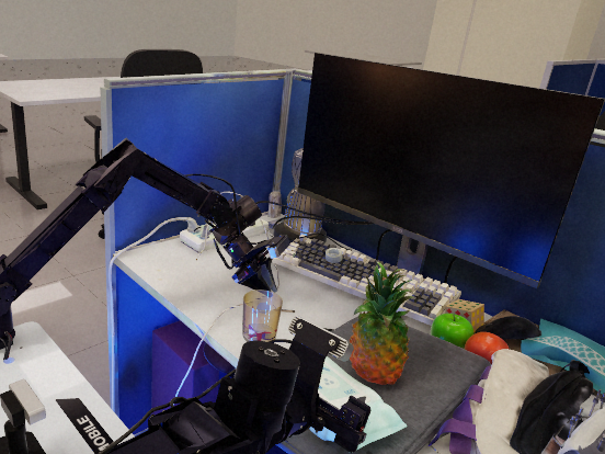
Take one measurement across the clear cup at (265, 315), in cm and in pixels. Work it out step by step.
Physical size ≈ 7.7 cm
Opposite edges: (242, 315), (280, 315)
Size in pixels = 280 − 242 = 38 px
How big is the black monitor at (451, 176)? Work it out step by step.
Physical size ≈ 60.8 cm
Opposite edges: (302, 153), (570, 196)
Size in pixels = √((570 − 302)² + (196 − 153)²) = 271 px
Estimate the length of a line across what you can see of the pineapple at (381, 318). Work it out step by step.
Physical size ≈ 20.3 cm
Opposite edges: (376, 383), (386, 273)
Size in pixels = √((386 − 376)² + (383 − 273)²) = 110 px
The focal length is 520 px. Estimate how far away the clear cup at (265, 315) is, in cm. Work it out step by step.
Depth = focal length × physical size / size in pixels = 520 × 7.7 / 38 = 105.4 cm
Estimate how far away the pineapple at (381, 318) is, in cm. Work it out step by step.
Depth = focal length × physical size / size in pixels = 520 × 20.3 / 110 = 96.0 cm
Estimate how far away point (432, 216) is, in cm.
113.8
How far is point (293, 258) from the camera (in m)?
1.354
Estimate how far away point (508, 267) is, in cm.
104.1
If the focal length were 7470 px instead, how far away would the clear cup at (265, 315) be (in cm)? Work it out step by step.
Depth = focal length × physical size / size in pixels = 7470 × 7.7 / 38 = 1513.7 cm
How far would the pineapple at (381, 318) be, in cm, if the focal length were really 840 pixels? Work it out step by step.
Depth = focal length × physical size / size in pixels = 840 × 20.3 / 110 = 155.0 cm
